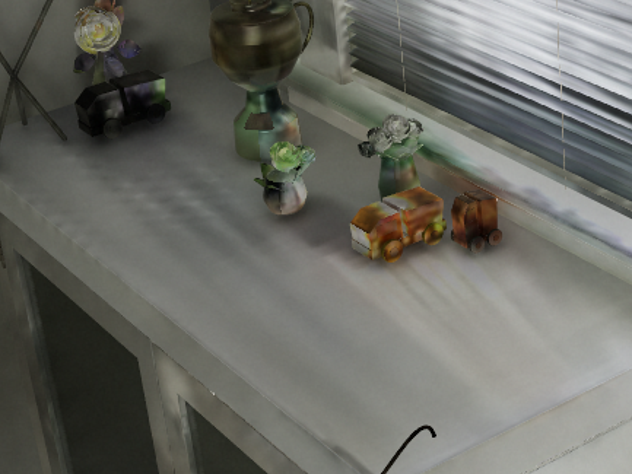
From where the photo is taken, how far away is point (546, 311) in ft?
6.184

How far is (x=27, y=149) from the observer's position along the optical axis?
96.45 inches

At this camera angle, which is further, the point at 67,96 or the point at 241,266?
the point at 67,96

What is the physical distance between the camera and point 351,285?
198.8 cm

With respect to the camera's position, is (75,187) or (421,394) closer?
(421,394)

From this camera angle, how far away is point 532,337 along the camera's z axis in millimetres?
1839

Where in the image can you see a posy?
(393, 136)

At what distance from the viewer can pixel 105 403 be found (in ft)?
7.877

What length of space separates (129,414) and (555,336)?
2.410ft

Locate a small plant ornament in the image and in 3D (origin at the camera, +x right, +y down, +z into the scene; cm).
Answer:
(289, 169), at (-3.4, -8.8, 215.7)

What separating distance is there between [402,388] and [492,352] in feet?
0.384

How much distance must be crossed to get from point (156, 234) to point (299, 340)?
0.355 metres

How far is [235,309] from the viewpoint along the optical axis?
1967 mm

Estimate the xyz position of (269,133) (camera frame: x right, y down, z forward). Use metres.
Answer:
(-0.065, -0.145, 2.296)

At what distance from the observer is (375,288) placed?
1976mm

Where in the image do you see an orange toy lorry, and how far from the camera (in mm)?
(402,209), 2018 mm

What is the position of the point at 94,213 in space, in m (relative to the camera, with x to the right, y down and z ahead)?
(-0.300, -0.032, 2.236)

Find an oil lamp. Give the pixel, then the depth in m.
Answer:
(238,47), 2.219 m

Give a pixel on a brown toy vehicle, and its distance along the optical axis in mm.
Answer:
(478,218), 2016 mm

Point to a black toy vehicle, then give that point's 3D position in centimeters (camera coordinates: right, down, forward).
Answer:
[99, 113], at (-31.8, -18.3, 242.8)

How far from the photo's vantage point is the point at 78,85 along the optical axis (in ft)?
8.470

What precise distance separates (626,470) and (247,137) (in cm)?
75.4

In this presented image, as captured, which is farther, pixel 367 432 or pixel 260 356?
pixel 260 356
